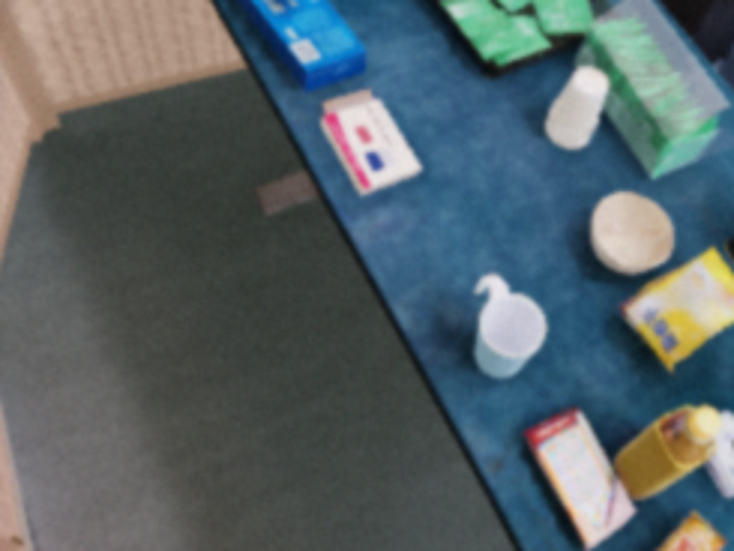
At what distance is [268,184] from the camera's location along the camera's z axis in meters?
1.920

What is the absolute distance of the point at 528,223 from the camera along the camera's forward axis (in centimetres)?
108.1

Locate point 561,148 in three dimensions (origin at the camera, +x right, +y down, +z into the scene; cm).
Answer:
(29.9, -19.2, 114.0)

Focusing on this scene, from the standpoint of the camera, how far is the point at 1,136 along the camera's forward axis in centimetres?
175.4

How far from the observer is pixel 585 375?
0.988m

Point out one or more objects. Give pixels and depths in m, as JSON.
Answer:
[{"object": "clear tea box", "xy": [630, 34], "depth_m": 1.089}, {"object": "yellow package", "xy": [672, 303], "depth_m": 0.971}, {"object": "blue cookie box", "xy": [301, 19], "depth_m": 1.150}, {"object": "light blue mug", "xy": [501, 339], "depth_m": 1.001}]

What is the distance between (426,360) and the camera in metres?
0.990

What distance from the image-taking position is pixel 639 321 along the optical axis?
96.3cm

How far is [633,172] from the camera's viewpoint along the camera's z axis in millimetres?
1128

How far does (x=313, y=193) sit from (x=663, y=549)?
49.53 inches

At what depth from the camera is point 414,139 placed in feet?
3.714

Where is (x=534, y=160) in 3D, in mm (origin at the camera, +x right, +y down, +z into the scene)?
(255, -170, 1128)
